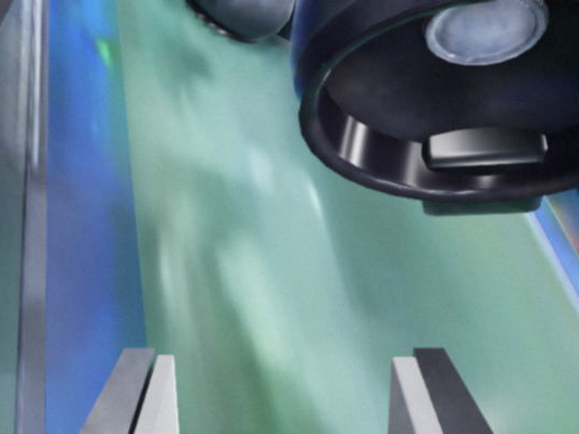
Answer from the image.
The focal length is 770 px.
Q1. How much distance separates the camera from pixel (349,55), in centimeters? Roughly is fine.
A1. Its depth is about 16 centimeters.

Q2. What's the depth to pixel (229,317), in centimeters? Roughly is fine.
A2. 34 centimeters or so.

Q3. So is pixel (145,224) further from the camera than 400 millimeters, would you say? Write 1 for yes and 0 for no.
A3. 0

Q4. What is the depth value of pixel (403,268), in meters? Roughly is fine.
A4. 0.47 meters or so.

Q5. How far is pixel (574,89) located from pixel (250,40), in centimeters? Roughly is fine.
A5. Looks like 38 centimeters.

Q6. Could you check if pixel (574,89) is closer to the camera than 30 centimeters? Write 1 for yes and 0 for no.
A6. 1

